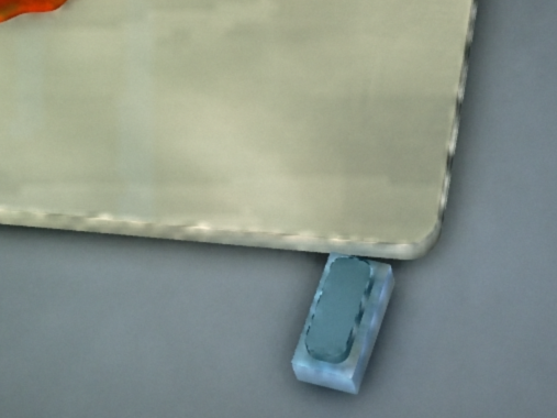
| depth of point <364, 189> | 477 mm |
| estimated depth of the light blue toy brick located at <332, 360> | 451 mm |
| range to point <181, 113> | 497 mm |
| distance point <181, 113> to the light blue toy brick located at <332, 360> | 86 mm |
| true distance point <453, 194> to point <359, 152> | 26 mm |
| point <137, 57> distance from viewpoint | 508 mm |
